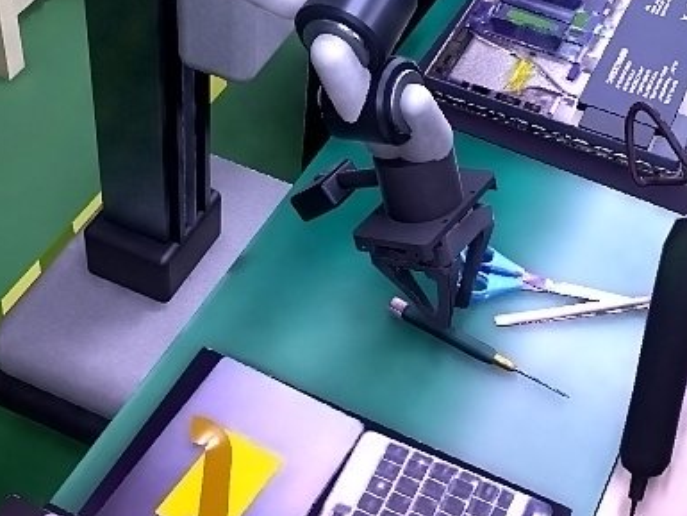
Depth of the orange-brown ribbon cable at (213, 499) from the viewer?
Answer: Approximately 87.9cm.
Compute the depth of the grey laptop cover at (291, 477) in camera coordinates.
Answer: It's 89.7cm away.
Give me the depth of the stool at (2, 11).
Answer: Its depth is about 227.6cm.
